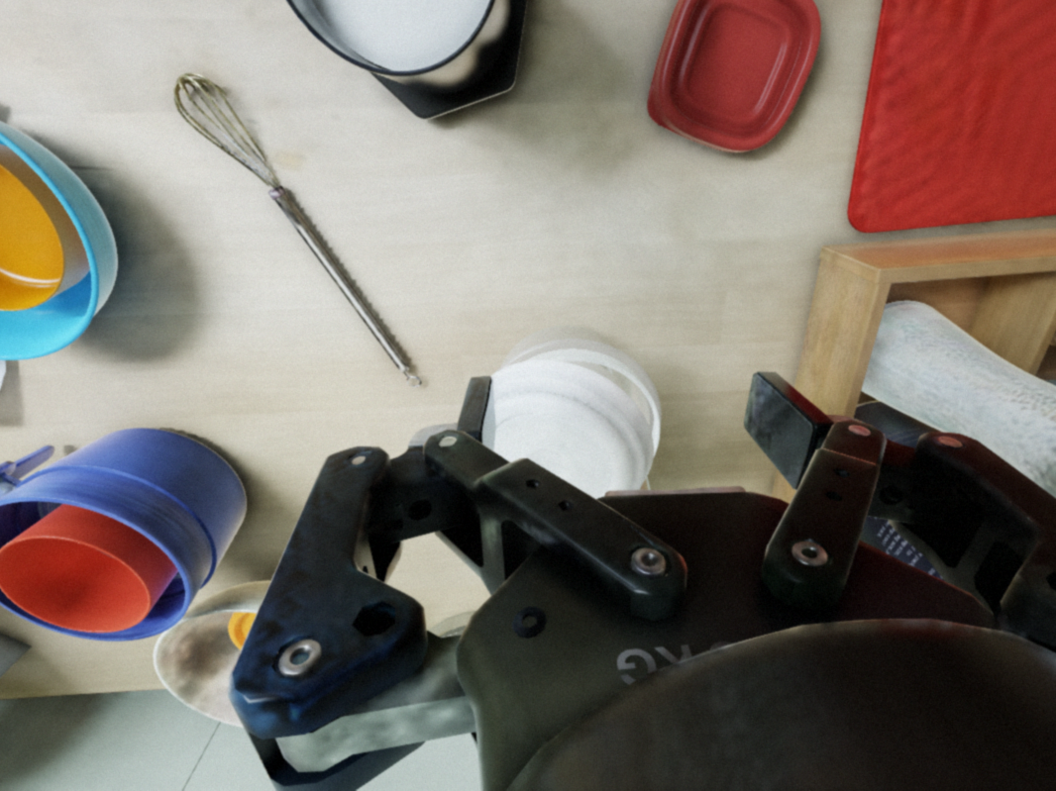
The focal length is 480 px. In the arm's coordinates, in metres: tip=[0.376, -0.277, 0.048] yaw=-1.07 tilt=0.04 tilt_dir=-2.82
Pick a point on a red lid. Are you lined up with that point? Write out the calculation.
Red lid: pixel (765, 68)
Where the gripper would land: (584, 292)
Offset right in the picture ≈ 0.080 m
Offset up in the picture ≈ 0.107 m
Picture right, in the arm's axes = (cos(yaw), sin(yaw)) = (cos(-1.07), sin(-1.07)) = (0.480, -0.877)
Picture up, in the arm's axes = (-sin(yaw), cos(yaw)) = (0.877, 0.480)
Move = offset right × picture right + offset up × picture up = 0.080 × (0.480, -0.877) + 0.107 × (0.877, 0.480) = (0.132, -0.019) m
New position = tip + move = (0.376, -0.277) + (0.132, -0.019) = (0.508, -0.296) m
Length of the move = √(0.132² + (-0.019)²) = 0.133 m
Lined up (within 0.02 m)? 0.133 ≥ 0.02, so no
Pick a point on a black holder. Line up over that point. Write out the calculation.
Black holder: pixel (478, 76)
Where the gripper would land: (584, 292)
Offset right in the picture ≈ -0.051 m
Offset up in the picture ≈ 0.101 m
Picture right, in the arm's axes = (cos(yaw), sin(yaw)) = (cos(-1.07), sin(-1.07)) = (0.480, -0.877)
Picture up, in the arm's axes = (-sin(yaw), cos(yaw)) = (0.877, 0.480)
Move = offset right × picture right + offset up × picture up = -0.051 × (0.480, -0.877) + 0.101 × (0.877, 0.480) = (0.064, 0.093) m
New position = tip + move = (0.376, -0.277) + (0.064, 0.093) = (0.440, -0.184) m
Length of the move = √(0.064² + 0.093²) = 0.113 m
Lined up already (within 0.02 m)? 0.113 ≥ 0.02, so no
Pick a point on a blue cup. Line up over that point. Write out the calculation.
Blue cup: pixel (222, 492)
Where the gripper would land: (584, 292)
Offset right in the picture ≈ -0.221 m
Offset up in the picture ≈ -0.117 m
Picture right, in the arm's axes = (cos(yaw), sin(yaw)) = (cos(-1.07), sin(-1.07)) = (0.480, -0.877)
Picture up, in the arm's axes = (-sin(yaw), cos(yaw)) = (0.877, 0.480)
Move = offset right × picture right + offset up × picture up = -0.221 × (0.480, -0.877) + (-0.117) × (0.877, 0.480) = (-0.209, 0.138) m
New position = tip + move = (0.376, -0.277) + (-0.209, 0.138) = (0.167, -0.139) m
Length of the move = √((-0.209)² + 0.138²) = 0.250 m
Lined up already (within 0.02 m)? 0.250 ≥ 0.02, so no
